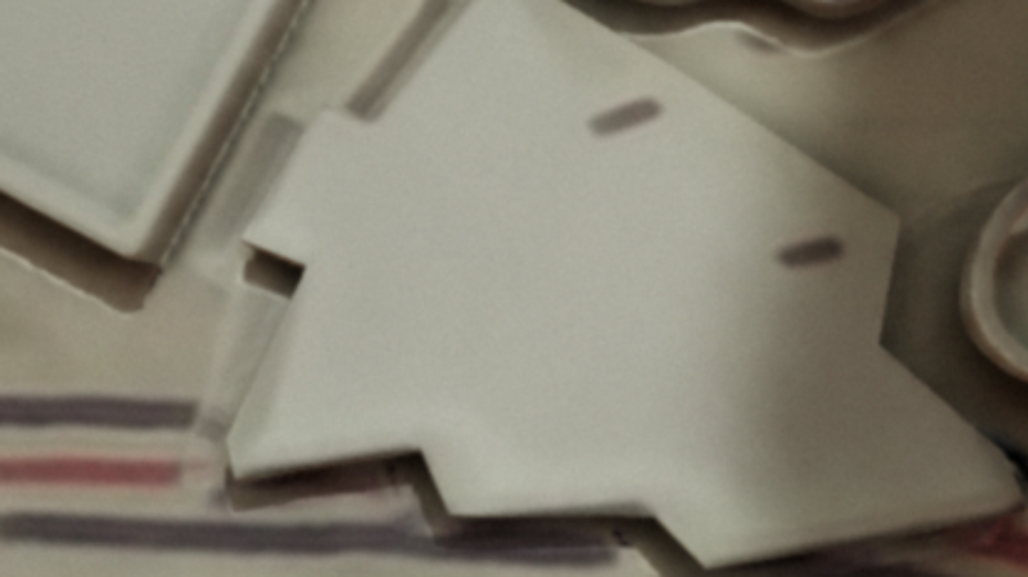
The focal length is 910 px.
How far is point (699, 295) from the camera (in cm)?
17.9
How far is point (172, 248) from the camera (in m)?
0.20
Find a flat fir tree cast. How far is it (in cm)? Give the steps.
Pixel: (675, 248)
Edges: (607, 514), (690, 77)
Span in the image = √((690 − 607)² + (514 − 77)²) = 445 px
Actual span ≈ 8.9 cm
Distance = focal length × actual span ÷ span in the image = 910 × 8.9 ÷ 445 = 18.2 cm
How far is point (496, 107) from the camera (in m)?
0.19
